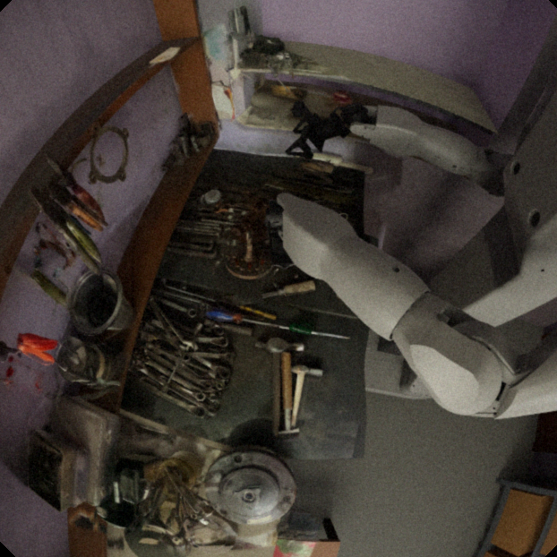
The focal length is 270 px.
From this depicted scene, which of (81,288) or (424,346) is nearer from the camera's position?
(424,346)

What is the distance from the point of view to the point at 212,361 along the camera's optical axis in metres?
0.651

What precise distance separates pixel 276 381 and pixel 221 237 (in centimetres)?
44.9

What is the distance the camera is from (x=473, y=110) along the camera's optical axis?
22.96 inches

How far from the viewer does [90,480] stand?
0.362 m

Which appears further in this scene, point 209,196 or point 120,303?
point 209,196

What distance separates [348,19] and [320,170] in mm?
647

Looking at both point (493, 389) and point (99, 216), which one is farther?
point (99, 216)

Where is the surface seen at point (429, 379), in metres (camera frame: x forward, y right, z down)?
(0.272, 0.184, 0.123)

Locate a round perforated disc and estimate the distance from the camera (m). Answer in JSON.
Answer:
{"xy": [242, 270], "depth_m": 0.694}

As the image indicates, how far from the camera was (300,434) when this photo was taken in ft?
1.878

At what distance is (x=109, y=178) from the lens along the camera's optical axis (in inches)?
16.25

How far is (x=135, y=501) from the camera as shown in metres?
0.394

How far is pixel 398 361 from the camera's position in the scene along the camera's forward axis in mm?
1167

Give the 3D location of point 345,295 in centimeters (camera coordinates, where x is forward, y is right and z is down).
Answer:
(37.9, 9.7, 2.4)

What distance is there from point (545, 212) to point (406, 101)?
0.941 metres

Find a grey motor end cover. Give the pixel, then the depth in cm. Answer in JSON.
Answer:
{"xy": [240, 478], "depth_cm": 44.3}

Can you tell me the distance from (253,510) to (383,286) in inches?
21.02

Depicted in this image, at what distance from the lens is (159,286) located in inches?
29.12
